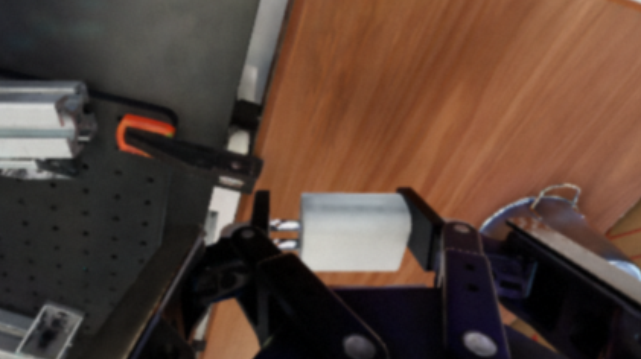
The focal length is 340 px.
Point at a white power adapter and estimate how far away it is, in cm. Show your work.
Pixel: (353, 221)
Edges: (298, 231), (411, 231)
Size in the image = 411 − 298 = 113 px
True size ≈ 4.9 cm
Depth = focal length × true size / size in the image = 340 × 4.9 / 113 = 14.7 cm
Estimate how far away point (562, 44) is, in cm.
22.8
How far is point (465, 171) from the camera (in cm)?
28.1
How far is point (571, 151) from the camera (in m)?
0.275
